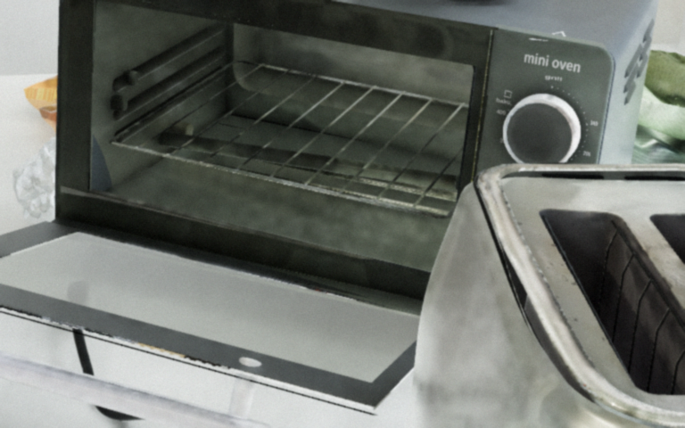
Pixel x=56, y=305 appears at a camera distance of 64.2 cm.
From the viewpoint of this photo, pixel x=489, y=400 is 44.6 cm away.
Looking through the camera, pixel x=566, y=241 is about 52.7 cm away.
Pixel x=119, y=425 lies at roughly 65.6 cm from the camera.
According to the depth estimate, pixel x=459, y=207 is 53.9 cm from the camera.
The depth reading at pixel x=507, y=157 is 69.2 cm.
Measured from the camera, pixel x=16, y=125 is 103.4 cm away.
